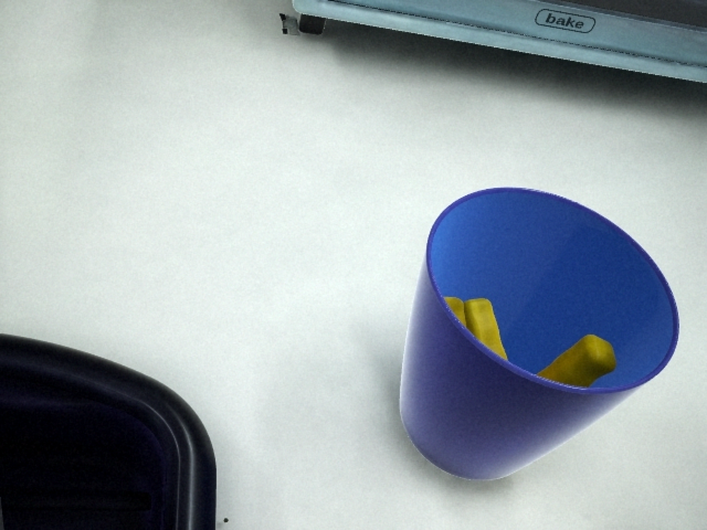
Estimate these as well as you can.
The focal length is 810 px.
Prompt: Does the point at x=37, y=417 fall at a range of less than 40 cm from the camera?
Response: Yes

Prompt: in the picture how much farther away the point at x=655, y=186 is than the blue cup seen at x=461, y=420
Reply in plain English.
Response: Taking the blue cup seen at x=461, y=420 as the reference, the point at x=655, y=186 is farther away by 18.1 cm.

Prompt: does the point at x=30, y=319 sit further than 60 cm away from the lens
Response: No

